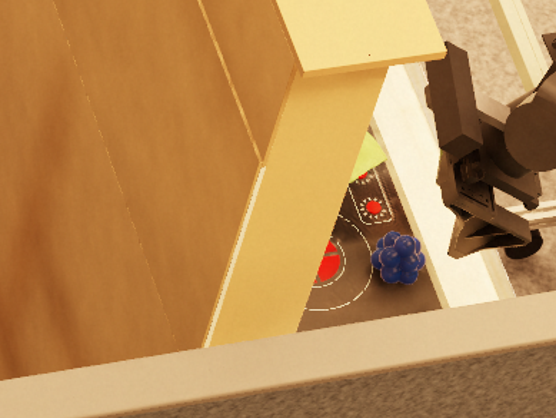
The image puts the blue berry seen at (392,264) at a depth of 3.45 m.
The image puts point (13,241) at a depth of 3.81 m.
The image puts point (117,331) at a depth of 3.54 m.
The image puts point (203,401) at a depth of 3.09 m.
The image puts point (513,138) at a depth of 3.25 m.
